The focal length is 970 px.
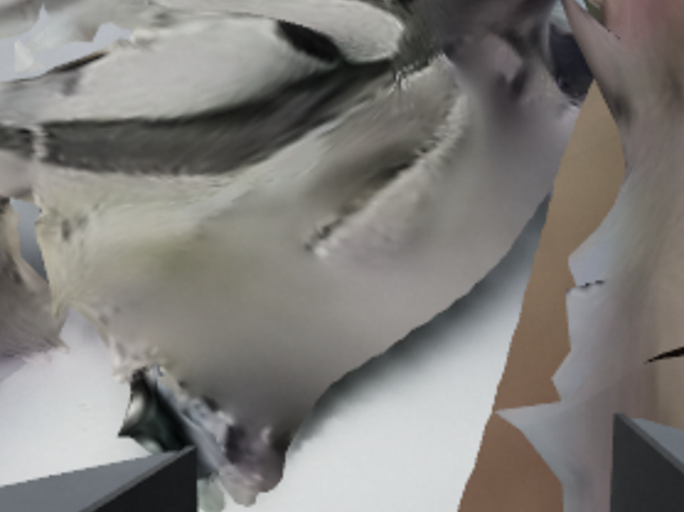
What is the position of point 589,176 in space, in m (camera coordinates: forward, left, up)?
(0.232, -0.060, 0.019)

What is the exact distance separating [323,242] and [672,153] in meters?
0.490

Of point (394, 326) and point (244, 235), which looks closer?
point (394, 326)

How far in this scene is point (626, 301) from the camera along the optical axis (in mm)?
151

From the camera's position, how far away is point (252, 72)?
52.2 cm

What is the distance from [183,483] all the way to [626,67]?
0.396 ft

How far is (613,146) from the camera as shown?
23.0cm

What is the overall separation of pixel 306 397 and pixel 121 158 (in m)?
0.188

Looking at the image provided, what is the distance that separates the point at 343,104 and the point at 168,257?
0.749ft

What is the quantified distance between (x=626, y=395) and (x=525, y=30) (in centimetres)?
51.3

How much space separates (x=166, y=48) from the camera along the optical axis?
61.0 centimetres

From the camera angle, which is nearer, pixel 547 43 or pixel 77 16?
pixel 547 43

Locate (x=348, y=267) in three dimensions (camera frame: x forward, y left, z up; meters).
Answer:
(0.621, -0.004, -0.007)

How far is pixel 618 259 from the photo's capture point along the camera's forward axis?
0.163m

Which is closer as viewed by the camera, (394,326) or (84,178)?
(394,326)

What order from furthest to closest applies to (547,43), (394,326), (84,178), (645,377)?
(84,178), (547,43), (394,326), (645,377)

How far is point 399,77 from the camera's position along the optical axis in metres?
0.501

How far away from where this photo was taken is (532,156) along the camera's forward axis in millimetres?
608

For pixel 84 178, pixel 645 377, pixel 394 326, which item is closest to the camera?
pixel 645 377

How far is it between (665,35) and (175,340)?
0.546 metres

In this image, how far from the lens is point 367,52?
1.621 feet

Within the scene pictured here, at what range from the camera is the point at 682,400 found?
0.116 metres

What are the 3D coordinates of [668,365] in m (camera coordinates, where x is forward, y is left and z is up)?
(0.120, -0.040, -0.014)
